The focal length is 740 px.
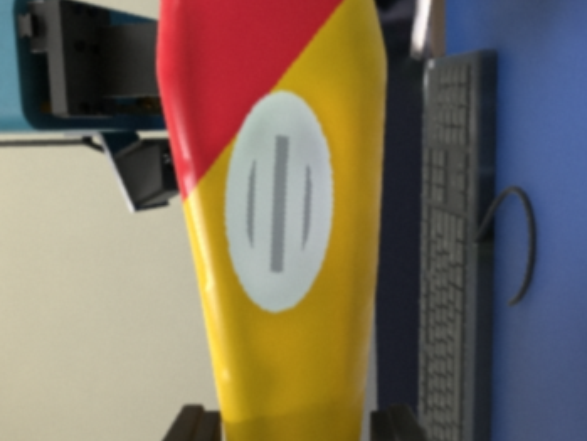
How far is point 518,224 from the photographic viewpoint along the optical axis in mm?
585

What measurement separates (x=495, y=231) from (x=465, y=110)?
11.0 cm

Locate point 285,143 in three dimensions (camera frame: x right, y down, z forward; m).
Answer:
(-0.001, -0.011, 0.111)

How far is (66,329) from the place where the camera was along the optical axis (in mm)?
1308

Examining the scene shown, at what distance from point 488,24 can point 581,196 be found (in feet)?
0.775

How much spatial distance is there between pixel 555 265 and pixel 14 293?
3.408 ft

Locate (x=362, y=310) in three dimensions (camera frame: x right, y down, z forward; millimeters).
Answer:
(11, 14, 116)

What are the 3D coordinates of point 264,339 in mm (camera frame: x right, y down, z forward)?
(-4, 19, 115)

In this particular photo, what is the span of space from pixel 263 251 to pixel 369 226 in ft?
0.056

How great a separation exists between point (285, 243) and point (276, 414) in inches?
1.08

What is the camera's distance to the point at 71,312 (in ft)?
4.282

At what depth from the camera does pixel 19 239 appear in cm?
128.7

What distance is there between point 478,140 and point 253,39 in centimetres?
55.0

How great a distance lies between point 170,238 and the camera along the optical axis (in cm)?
129.8

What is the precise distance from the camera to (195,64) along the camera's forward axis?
110 millimetres

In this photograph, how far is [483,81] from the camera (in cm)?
62.4

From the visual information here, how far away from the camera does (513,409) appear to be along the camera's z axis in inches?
24.01

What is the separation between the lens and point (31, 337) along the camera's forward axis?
1307mm
